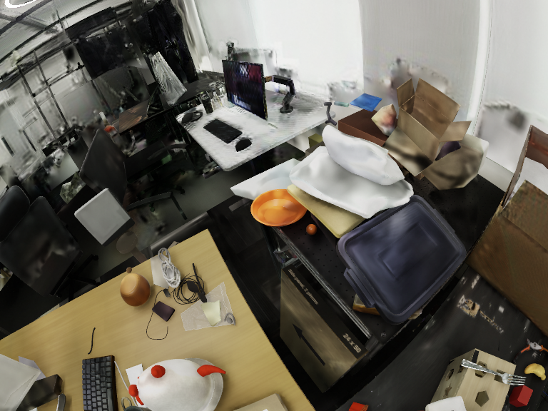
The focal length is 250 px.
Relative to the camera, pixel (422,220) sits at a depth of 64.5 cm.
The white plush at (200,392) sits 42.3 cm from the camera.
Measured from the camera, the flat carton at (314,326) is 79.6 cm away.
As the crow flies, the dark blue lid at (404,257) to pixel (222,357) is 54.9 cm.
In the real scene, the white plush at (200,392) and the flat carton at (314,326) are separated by 47.8 cm, point to point.
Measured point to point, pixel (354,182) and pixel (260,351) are 52.1 cm apart.
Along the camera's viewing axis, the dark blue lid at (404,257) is 57.8 cm out.
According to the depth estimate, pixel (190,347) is 61.4 cm from the camera.
